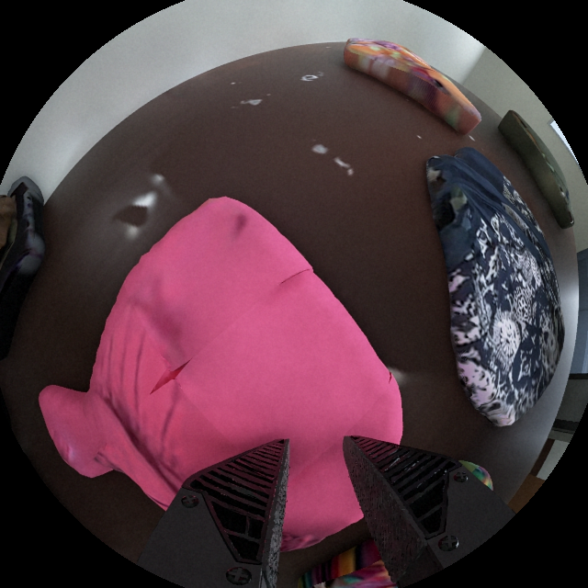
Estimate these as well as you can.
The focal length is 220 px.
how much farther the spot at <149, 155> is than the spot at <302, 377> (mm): 56
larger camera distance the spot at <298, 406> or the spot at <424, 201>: spot at <424, 201>
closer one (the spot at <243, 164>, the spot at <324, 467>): spot at <324, 467>
